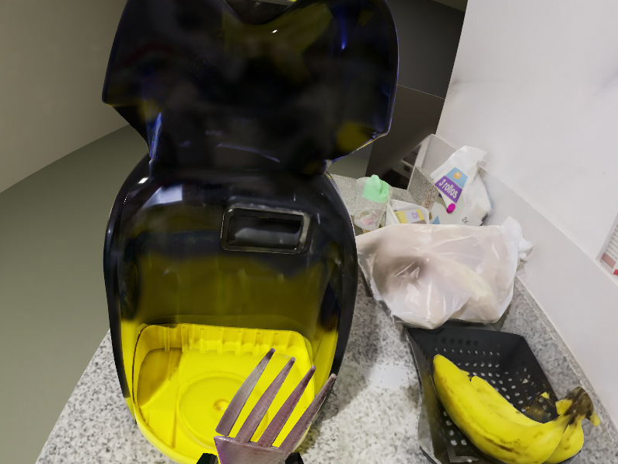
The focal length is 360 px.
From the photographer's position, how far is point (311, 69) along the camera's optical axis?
0.847 ft

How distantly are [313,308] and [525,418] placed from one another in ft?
0.90

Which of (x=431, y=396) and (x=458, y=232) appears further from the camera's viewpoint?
(x=458, y=232)

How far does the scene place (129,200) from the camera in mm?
276

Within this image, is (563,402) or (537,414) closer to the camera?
(563,402)

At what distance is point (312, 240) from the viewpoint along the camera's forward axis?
33.5cm

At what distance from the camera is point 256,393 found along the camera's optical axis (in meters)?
0.34

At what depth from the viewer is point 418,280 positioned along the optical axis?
46.7 cm

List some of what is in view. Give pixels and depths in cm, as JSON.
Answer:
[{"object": "plastic bag", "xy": [441, 278], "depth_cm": 45.6}, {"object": "bananas", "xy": [473, 405], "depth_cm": 34.0}, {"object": "white printed package", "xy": [458, 178], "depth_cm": 70.4}]

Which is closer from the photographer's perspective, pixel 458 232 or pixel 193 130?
pixel 193 130

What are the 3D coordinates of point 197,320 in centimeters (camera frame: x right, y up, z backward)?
(-11.6, -9.2, -35.8)

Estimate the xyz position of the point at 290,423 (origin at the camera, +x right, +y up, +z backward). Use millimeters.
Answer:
(-15, -179, -307)

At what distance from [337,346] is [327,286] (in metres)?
0.06

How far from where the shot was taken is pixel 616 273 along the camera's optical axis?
364 mm

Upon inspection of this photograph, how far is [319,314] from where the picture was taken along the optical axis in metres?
0.35

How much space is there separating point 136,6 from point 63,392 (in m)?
1.41

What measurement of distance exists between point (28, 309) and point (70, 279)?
12.29 inches

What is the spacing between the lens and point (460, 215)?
0.68 m
